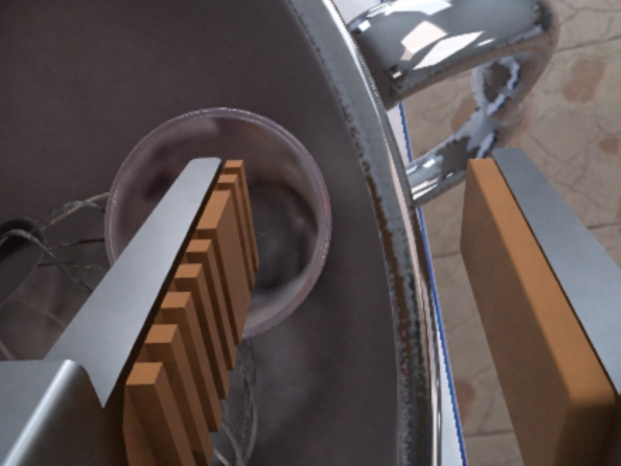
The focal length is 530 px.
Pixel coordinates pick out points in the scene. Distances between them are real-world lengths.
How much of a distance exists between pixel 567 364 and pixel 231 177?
0.042 m

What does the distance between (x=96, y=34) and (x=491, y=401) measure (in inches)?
36.08

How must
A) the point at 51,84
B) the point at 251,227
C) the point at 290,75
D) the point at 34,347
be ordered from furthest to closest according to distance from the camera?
the point at 34,347 → the point at 51,84 → the point at 290,75 → the point at 251,227

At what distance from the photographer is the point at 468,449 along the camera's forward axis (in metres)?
0.934

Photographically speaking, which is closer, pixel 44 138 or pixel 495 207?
pixel 495 207

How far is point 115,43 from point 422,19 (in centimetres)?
14.3

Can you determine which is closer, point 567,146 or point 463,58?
point 463,58

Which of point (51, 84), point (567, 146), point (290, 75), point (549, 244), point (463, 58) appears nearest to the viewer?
point (549, 244)

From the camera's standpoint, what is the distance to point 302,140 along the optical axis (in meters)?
0.208

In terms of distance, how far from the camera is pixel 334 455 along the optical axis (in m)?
0.205

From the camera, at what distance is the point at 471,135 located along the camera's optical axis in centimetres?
18.4

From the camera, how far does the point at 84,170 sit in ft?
0.812

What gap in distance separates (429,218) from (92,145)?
817 mm

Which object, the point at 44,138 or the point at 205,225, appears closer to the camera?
the point at 205,225

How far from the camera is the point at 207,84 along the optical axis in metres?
0.211

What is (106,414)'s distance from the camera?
3.7 cm

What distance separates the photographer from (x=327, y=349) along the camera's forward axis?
229 mm

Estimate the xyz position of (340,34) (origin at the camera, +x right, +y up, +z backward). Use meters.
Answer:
(0.004, 0.026, -0.071)

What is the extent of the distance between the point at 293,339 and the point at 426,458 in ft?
0.583

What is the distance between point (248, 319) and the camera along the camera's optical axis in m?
0.174

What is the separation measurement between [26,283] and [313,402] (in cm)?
14.1

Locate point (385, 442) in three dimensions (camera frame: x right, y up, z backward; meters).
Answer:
(0.025, -0.070, -0.176)

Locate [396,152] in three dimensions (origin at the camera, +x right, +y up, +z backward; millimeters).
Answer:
(11, 10, -68)
